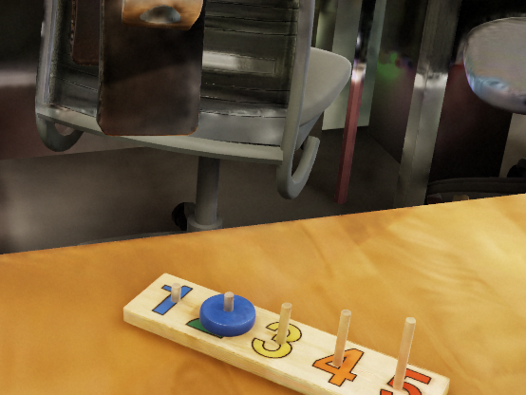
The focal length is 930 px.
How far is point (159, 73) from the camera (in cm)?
19.9
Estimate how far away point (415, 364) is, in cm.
62.3
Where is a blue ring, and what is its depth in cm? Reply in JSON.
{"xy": [235, 323], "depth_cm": 61.1}
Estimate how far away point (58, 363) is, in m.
0.594
